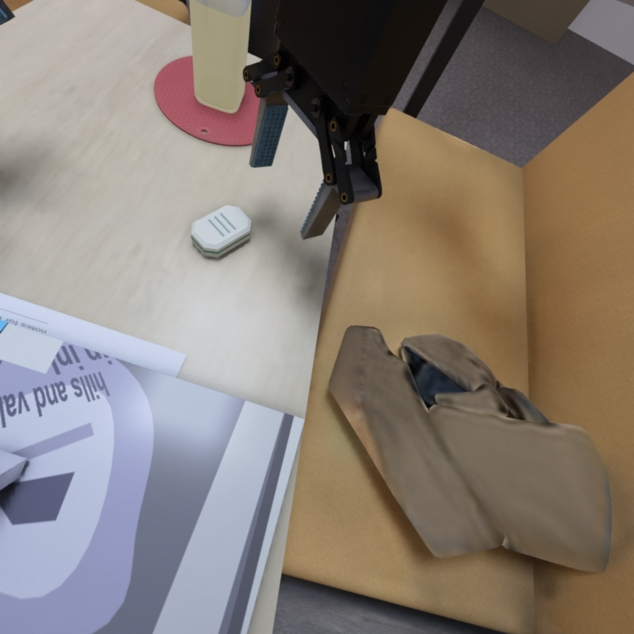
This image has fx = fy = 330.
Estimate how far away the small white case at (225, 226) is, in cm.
37.5
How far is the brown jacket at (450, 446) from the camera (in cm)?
58.5
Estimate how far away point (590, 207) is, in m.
0.837
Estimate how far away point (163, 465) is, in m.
0.269
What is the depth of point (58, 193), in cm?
35.8
